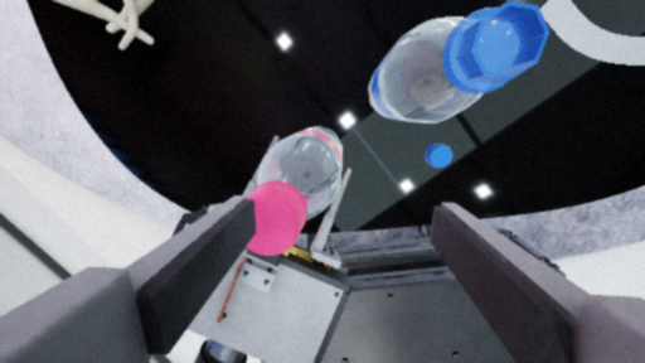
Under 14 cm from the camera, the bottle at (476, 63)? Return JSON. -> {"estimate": true}
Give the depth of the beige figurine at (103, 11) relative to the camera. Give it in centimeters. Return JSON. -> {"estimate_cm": 28.1}
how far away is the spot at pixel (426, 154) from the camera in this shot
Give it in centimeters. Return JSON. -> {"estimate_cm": 31.5}
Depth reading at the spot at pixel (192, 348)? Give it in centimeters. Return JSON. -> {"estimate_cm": 99.6}
